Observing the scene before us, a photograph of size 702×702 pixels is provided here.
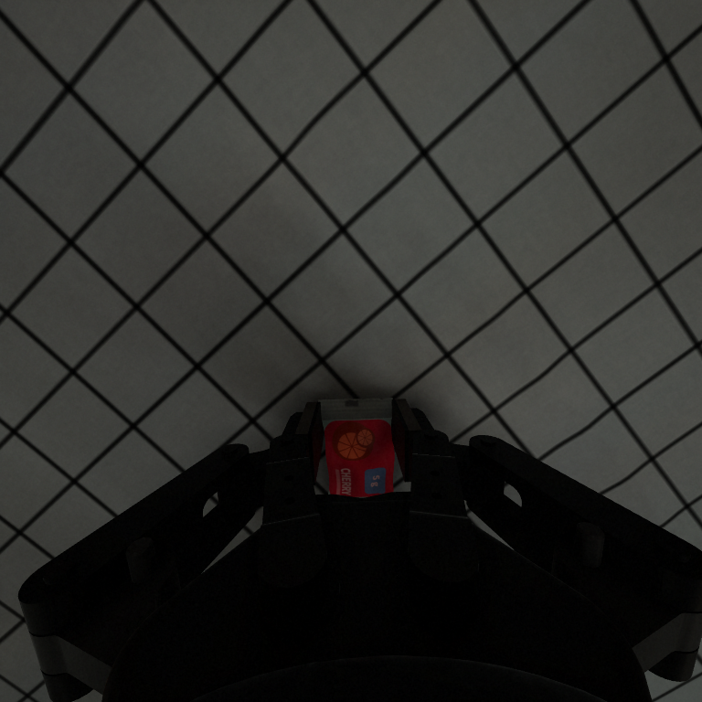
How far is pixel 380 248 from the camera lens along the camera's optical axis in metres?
0.141

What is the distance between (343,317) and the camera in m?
0.147

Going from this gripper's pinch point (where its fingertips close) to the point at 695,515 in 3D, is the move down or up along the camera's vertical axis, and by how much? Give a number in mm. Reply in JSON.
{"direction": "down", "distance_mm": 55}

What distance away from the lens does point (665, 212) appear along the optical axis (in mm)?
138

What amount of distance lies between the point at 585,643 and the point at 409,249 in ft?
0.426

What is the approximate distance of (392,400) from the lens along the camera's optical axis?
14.9 cm

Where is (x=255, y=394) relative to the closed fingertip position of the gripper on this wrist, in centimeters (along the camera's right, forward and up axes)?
(-5.0, 0.4, 1.4)

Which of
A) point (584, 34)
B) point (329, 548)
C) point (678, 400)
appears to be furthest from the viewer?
point (678, 400)

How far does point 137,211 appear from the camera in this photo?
0.137m

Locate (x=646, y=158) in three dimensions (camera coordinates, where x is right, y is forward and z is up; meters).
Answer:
(0.127, 0.133, 0.082)

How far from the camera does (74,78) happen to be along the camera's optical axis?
0.126m

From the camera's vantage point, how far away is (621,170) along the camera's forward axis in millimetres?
134

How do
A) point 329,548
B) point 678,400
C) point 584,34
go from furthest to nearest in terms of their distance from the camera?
point 678,400, point 584,34, point 329,548

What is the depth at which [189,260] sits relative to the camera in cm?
14.1

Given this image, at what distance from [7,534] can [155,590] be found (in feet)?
0.619

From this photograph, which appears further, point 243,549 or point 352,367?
point 352,367

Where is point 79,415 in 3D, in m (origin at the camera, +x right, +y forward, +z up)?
(-0.137, 0.157, -0.032)

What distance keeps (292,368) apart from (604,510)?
0.122 meters

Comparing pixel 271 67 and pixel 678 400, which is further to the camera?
pixel 678 400

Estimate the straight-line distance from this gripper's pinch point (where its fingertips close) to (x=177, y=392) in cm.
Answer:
9.0

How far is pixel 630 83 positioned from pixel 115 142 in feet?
0.703

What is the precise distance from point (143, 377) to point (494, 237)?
0.585 ft

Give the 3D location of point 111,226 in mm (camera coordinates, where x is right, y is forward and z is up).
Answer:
(-106, 138, 55)

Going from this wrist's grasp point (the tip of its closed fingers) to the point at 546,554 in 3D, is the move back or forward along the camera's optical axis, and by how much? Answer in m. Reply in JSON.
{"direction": "back", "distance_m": 0.069}

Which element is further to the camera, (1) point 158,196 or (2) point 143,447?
(2) point 143,447

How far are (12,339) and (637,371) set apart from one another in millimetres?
303

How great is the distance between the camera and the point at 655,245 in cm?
14.1
